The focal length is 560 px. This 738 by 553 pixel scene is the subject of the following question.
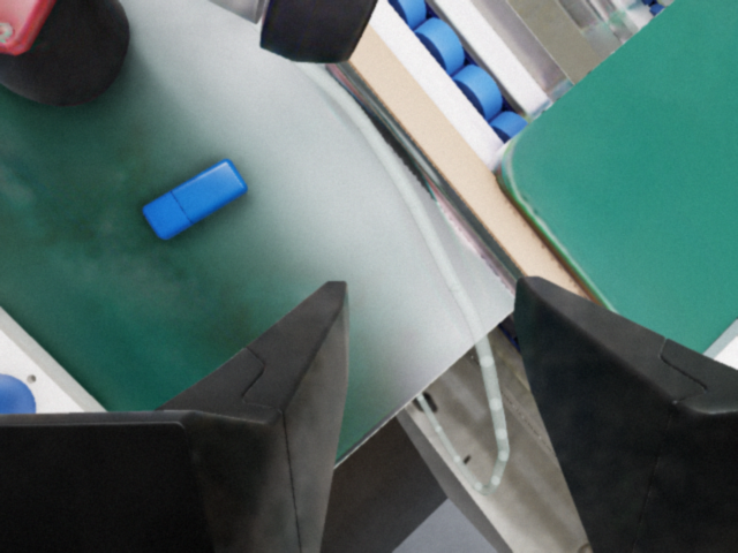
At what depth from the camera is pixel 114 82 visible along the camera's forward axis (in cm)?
33.5

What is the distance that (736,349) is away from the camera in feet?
1.050

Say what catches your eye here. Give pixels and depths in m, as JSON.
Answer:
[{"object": "pale air hose", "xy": [354, 111], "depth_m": 0.328}, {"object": "blue rounded block", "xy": [209, 190], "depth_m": 0.324}]

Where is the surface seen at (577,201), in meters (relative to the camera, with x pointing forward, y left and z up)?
(0.315, -0.118, 0.043)

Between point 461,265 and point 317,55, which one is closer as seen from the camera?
point 317,55

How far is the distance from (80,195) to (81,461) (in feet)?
1.096

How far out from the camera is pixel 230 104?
341 mm

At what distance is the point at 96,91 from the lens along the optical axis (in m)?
0.324

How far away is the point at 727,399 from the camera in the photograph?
2.44 inches

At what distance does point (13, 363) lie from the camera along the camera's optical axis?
303 mm

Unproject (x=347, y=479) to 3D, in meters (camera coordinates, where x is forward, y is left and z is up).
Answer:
(0.523, 0.020, -0.191)

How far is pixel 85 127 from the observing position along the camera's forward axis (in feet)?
1.092

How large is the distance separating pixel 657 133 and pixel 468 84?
0.370 feet

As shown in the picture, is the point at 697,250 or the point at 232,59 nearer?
the point at 697,250

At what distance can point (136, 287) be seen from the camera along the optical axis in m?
0.334

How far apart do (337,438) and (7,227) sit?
0.315m

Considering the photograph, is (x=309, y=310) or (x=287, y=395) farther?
(x=309, y=310)

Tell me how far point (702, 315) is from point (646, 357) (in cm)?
29.3
